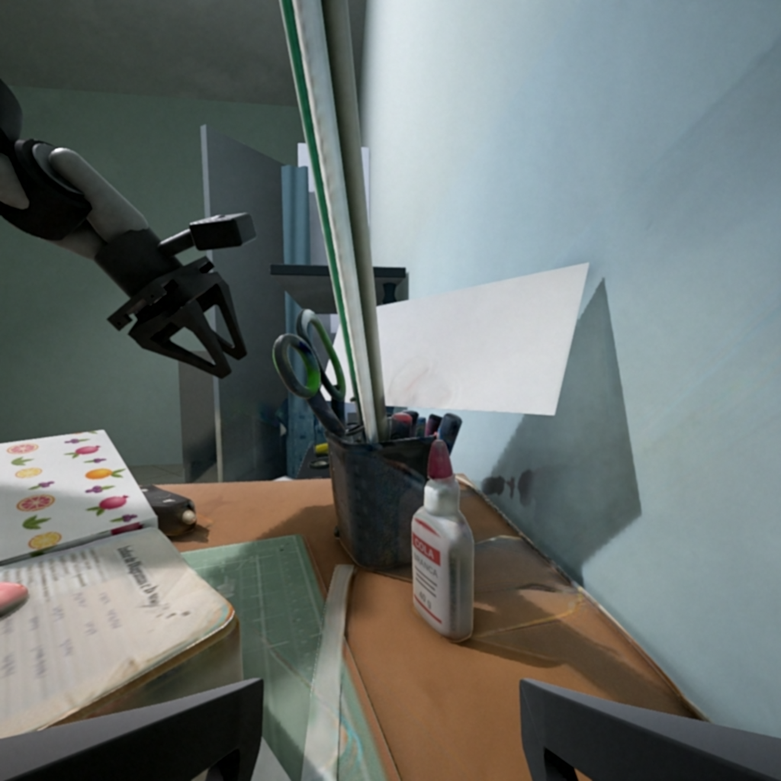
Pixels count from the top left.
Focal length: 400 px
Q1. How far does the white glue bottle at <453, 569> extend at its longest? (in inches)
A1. 3.6 inches

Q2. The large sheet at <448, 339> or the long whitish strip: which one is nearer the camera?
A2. The long whitish strip

